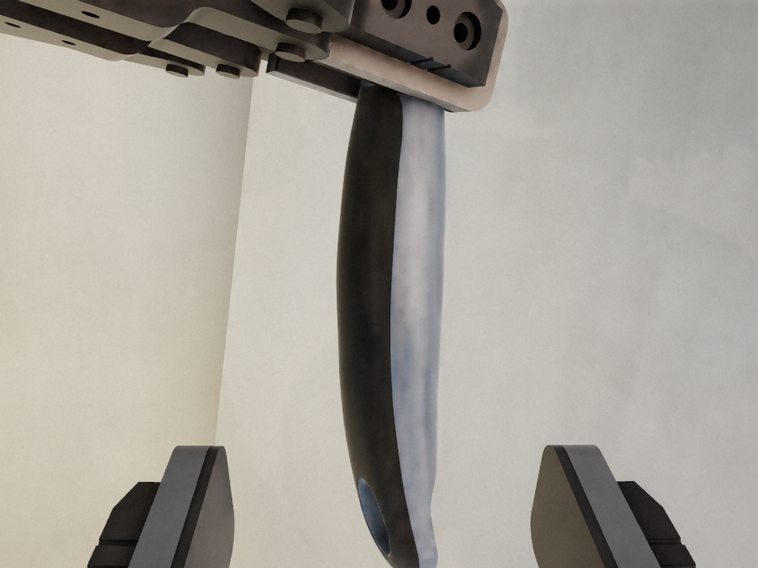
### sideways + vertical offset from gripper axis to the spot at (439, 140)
Right 0.013 metres, up 0.041 metres

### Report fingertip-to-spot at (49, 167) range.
Approximately 0.334 metres

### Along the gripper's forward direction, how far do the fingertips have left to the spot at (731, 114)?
Approximately 0.112 metres

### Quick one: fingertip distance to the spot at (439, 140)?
Approximately 0.072 metres

